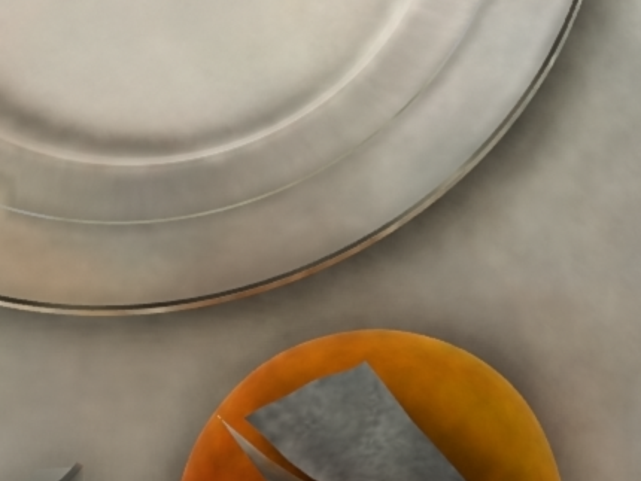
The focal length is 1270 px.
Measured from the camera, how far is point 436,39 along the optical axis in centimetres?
21.0

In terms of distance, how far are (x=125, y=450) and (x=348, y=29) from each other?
0.082 meters

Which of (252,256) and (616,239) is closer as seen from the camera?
(252,256)

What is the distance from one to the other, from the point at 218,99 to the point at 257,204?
28mm

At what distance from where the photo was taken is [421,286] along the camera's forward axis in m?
0.220

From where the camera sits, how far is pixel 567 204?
22.1 centimetres

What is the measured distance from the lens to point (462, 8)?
0.210 m

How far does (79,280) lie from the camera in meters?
0.197

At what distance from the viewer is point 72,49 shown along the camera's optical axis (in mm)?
226

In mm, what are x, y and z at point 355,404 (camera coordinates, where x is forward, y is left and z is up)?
(146, -4, -19)

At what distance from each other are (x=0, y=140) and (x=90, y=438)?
0.052 metres

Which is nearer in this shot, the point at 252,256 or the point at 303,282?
the point at 252,256

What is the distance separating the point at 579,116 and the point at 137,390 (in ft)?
0.297

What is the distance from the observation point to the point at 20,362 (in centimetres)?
22.1

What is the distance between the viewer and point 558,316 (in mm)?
217

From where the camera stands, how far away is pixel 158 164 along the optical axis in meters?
0.210

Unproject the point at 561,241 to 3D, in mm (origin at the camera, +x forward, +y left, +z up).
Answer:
(220, -42, 0)

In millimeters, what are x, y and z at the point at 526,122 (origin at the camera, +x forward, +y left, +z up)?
(225, -37, 21)

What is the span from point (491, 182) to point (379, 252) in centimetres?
2.3
